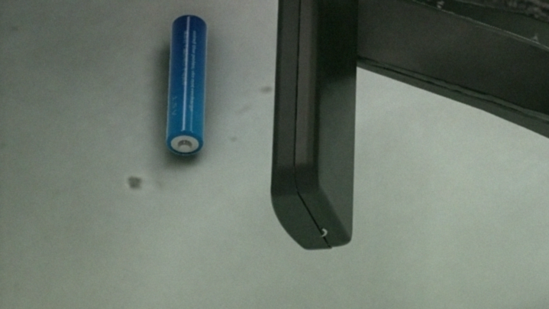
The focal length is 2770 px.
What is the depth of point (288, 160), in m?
0.612
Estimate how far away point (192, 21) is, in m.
0.779
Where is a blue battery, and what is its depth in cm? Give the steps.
Position in the image: (189, 104)
Edges: (168, 84), (205, 85)
Size in the image = √((205 − 168)² + (85 − 84)²) = 37 px
Actual size ≈ 1.0 cm
Distance = focal length × actual size / size in the image = 2770 × 1.0 / 37 = 74.9 cm
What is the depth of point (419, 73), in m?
0.657
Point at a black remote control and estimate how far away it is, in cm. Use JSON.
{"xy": [317, 141], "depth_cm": 61.4}
